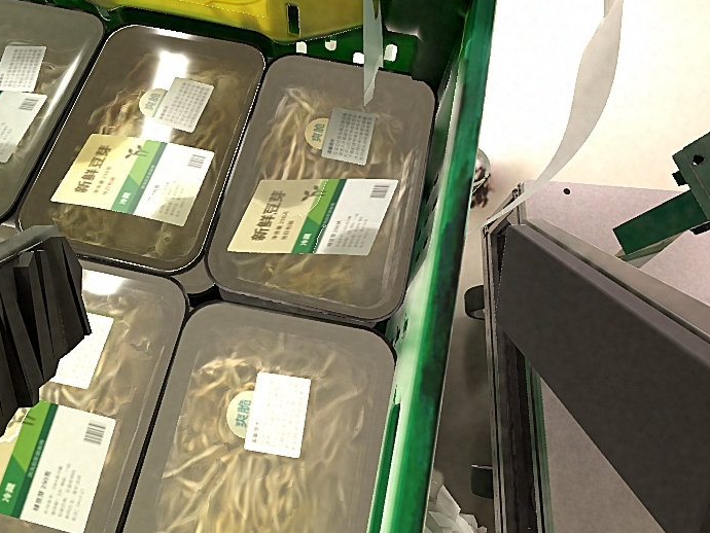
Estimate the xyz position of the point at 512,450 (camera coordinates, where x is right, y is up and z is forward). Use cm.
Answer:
(22.2, -26.0, 70.1)

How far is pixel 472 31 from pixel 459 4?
0.129 ft

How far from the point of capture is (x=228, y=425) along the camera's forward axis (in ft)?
0.833

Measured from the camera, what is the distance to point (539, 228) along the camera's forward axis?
0.262 feet

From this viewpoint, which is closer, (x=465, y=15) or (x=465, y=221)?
(x=465, y=221)

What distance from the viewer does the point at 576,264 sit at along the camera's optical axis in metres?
0.067

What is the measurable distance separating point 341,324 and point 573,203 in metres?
0.520

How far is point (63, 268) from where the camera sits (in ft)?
0.240

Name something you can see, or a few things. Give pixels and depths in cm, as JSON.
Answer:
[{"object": "white label strip", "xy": [603, 58], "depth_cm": 28.4}]

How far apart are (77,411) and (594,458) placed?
548 millimetres

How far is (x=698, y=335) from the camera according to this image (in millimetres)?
49

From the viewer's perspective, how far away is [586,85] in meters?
0.285

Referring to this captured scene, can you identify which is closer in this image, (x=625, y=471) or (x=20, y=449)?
(x=625, y=471)

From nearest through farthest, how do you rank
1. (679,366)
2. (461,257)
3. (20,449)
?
(679,366) → (461,257) → (20,449)

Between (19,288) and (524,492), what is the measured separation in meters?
0.739

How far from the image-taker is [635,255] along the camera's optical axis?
1.217 ft

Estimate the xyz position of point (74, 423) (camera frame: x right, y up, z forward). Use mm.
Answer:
(-151, -84, 244)

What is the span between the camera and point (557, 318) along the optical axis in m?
0.069
